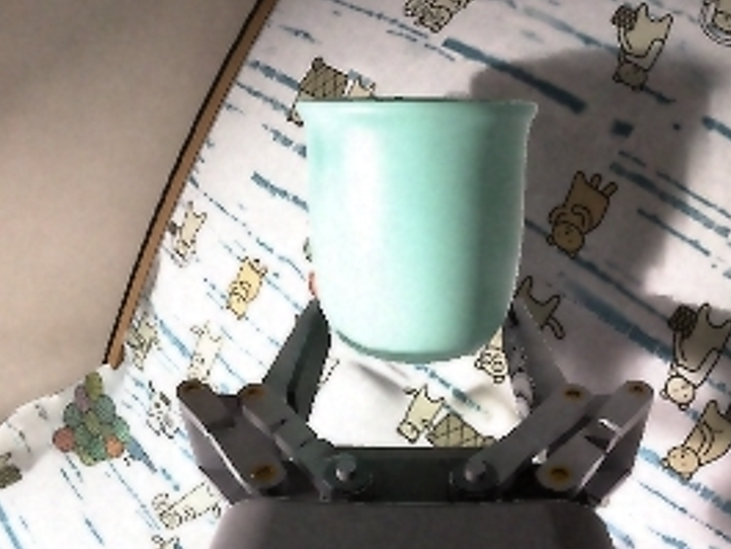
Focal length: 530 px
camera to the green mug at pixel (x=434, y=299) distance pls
164 mm or so.
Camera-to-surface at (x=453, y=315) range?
Close to 168 mm.
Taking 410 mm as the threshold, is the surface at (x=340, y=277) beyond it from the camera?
No
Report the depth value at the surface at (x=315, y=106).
Approximately 157 mm.
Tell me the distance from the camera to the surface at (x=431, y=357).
The depth is 177 mm.
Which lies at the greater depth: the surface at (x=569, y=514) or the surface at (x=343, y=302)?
The surface at (x=343, y=302) is further.
